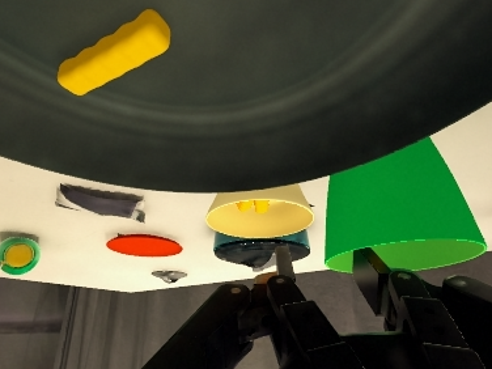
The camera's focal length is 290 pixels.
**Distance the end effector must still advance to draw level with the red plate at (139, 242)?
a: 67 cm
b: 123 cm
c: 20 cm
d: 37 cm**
c

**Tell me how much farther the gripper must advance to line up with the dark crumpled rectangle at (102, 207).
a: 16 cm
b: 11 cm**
b

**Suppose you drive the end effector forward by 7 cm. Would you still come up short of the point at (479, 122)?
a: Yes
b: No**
b

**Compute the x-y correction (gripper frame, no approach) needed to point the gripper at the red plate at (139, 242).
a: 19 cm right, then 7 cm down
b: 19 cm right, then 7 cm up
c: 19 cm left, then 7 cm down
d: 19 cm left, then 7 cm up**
c

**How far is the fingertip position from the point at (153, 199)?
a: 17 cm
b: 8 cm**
a

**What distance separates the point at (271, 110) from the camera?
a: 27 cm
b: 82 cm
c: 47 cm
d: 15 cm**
d

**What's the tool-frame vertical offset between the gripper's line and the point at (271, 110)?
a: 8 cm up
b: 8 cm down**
a

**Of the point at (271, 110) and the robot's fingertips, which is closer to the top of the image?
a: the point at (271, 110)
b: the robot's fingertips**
a

